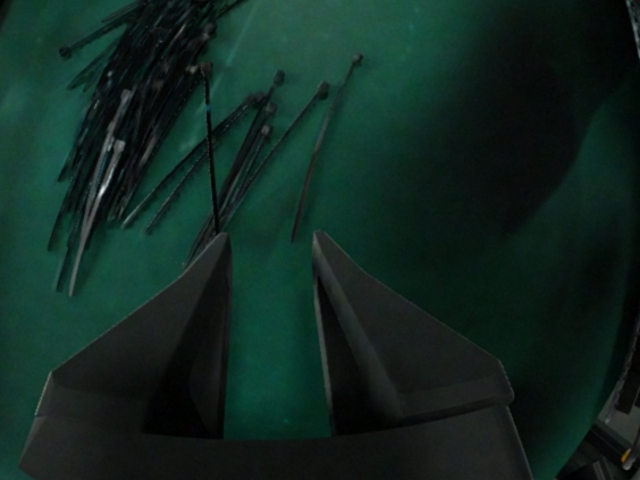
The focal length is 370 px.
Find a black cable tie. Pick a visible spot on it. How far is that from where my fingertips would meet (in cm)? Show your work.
Where the fingertips would meet: at (271, 246), depth ≈ 11.9 cm
Black cable tie: at (205, 70), depth ≈ 14.2 cm
Ahead = object depth - fingertip depth = 14.2 - 11.9 = 2.3 cm
Right of the fingertips ≈ -2.7 cm
Down from the fingertips ≈ -6.7 cm
Total distance = √(ahead² + right² + down²) = √(2.3² + (-2.7)² + (-6.7)²) = 7.6 cm
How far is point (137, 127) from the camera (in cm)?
14.4
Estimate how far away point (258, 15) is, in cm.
14.7
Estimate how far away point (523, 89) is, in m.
0.148
